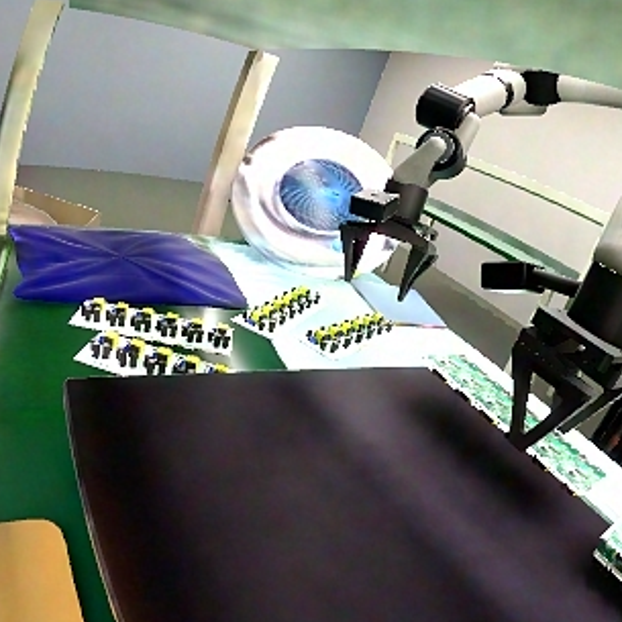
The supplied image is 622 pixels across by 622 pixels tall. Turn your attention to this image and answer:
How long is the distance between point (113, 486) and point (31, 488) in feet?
0.32

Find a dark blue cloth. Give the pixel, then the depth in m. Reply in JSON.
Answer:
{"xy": [149, 278], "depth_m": 0.621}

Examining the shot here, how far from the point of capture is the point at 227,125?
0.81 metres

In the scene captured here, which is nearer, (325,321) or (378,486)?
(378,486)

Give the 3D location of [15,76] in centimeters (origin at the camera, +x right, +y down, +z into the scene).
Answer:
(-43.7, -35.0, 53.5)

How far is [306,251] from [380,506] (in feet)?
2.02

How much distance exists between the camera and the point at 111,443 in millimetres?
254

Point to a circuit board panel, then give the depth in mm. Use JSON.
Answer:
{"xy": [335, 337], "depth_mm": 597}

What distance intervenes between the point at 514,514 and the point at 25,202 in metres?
2.08

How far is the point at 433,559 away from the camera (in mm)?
236

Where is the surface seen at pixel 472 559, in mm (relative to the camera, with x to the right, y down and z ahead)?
(95, 150, 241)

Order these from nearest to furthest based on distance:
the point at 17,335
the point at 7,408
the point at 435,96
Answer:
the point at 7,408, the point at 17,335, the point at 435,96

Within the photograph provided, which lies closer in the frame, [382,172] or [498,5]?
[498,5]

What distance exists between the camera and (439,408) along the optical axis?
0.41m

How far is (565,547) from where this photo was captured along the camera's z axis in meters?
0.27

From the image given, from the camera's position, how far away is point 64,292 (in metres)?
0.52

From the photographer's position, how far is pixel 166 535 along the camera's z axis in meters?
0.21

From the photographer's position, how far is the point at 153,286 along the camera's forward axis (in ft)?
1.97

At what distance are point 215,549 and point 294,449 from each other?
103 millimetres
